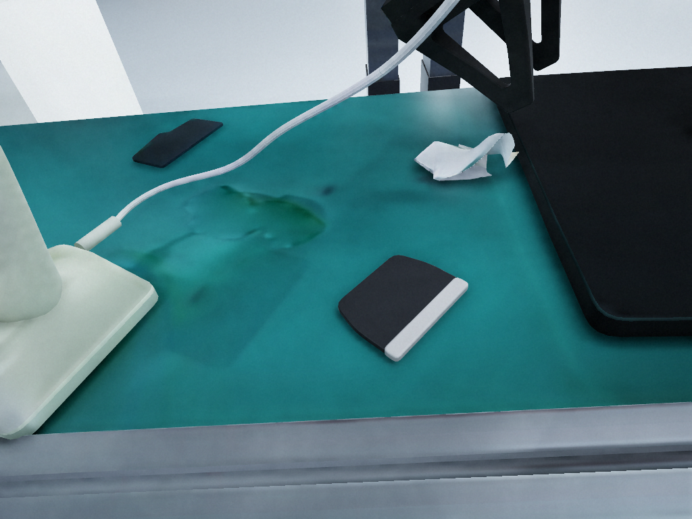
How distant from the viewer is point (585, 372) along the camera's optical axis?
178 millimetres

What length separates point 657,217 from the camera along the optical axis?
0.224 meters

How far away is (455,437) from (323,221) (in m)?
0.146

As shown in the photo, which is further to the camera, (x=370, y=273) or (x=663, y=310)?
(x=370, y=273)

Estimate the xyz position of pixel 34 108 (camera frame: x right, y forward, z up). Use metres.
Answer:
(-0.705, 0.999, 0.342)

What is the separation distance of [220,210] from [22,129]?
0.253 metres

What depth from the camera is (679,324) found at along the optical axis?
0.181m

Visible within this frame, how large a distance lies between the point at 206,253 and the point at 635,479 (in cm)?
21.8

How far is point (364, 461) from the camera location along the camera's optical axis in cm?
15.7

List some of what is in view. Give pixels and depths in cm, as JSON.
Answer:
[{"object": "white paper scrap", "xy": [449, 157], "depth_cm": 28.8}, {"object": "flat black plate", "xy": [160, 154], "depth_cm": 33.5}, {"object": "white cable", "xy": [390, 64], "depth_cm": 14.8}]

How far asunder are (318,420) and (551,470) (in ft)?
0.274

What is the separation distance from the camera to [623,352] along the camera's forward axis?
18.4cm

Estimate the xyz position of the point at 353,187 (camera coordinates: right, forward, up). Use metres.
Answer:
(0.005, 0.287, 0.047)

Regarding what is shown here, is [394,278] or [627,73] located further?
[627,73]

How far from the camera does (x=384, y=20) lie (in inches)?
24.74

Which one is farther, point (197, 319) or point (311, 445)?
point (197, 319)

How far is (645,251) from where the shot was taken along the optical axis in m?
0.208

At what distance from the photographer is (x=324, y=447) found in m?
0.160
